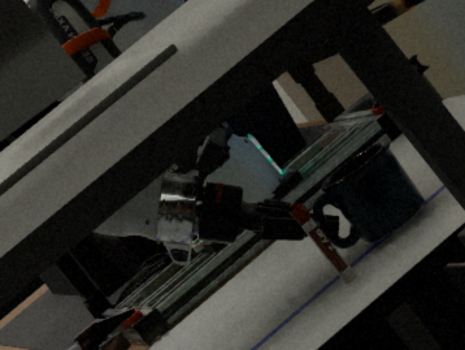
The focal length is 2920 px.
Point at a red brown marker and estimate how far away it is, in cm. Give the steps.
Position in the image: (318, 236)
Endpoints: (306, 222), (352, 280)
Span in the image = √((352 − 306)² + (280 − 222)²) = 74 px
Actual span ≈ 9.2 cm
Distance = focal length × actual span / span in the image = 2920 × 9.2 / 74 = 363.0 cm
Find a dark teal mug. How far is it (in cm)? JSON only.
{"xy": [373, 198], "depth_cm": 367.0}
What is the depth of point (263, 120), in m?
4.466
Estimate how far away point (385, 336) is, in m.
4.262
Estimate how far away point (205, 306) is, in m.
4.124
